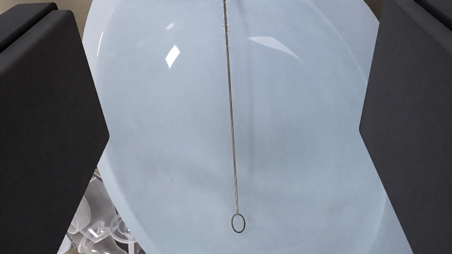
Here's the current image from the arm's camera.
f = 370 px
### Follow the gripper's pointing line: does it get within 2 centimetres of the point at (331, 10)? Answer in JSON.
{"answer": false}

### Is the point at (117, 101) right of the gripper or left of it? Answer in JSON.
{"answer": "left"}

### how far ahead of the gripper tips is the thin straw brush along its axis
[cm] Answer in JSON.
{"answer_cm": 11}

